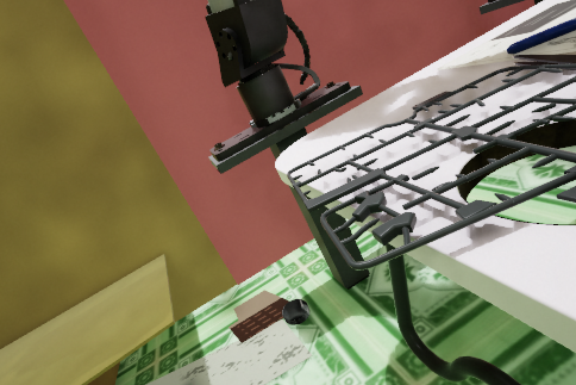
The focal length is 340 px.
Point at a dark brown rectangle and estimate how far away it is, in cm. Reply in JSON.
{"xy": [248, 323], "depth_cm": 55.6}
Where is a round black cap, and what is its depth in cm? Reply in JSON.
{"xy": [295, 312], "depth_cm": 50.7}
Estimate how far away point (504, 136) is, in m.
0.146
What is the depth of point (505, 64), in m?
0.258
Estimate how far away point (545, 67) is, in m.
0.195
